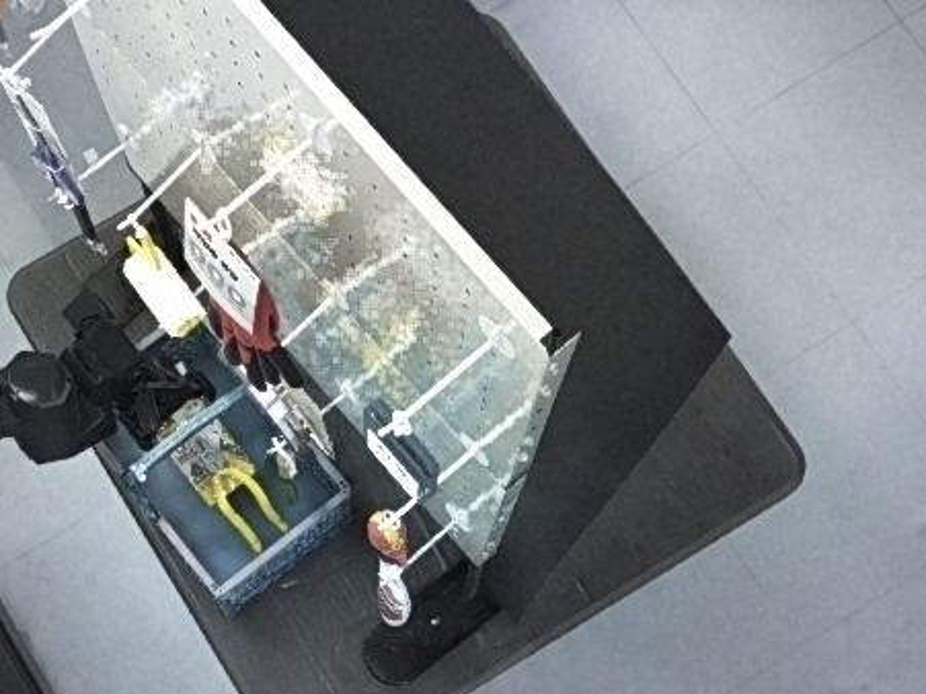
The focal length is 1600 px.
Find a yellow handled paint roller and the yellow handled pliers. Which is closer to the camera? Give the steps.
Yellow handled paint roller: at (185, 315), depth ≈ 151.3 cm
Yellow handled pliers: at (224, 458), depth ≈ 191.9 cm
Compare the depths: 151.3 < 191.9
Closer to the camera: yellow handled paint roller
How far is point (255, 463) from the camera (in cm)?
200.3
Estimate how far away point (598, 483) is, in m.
1.281
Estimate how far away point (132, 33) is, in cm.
128.8
